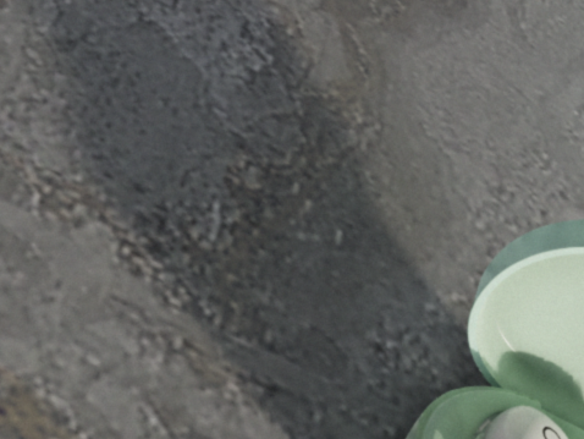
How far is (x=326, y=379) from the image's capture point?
23.9cm

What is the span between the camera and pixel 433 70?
32.1 centimetres

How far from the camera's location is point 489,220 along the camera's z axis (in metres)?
0.291

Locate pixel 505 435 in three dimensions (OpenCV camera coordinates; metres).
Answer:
(0.033, 0.033, 0.214)

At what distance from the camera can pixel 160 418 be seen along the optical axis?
0.714 ft

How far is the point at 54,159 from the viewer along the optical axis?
24.7 centimetres

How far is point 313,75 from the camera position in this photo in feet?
0.982

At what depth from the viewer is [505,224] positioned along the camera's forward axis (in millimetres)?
293

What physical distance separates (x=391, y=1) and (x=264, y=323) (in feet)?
0.389

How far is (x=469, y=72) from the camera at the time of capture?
0.327m

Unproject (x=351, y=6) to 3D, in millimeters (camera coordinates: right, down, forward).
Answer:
(14, -49, 324)

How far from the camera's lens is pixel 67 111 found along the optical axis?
10.12 inches

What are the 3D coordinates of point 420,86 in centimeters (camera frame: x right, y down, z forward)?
(2.9, -3.0, 31.4)
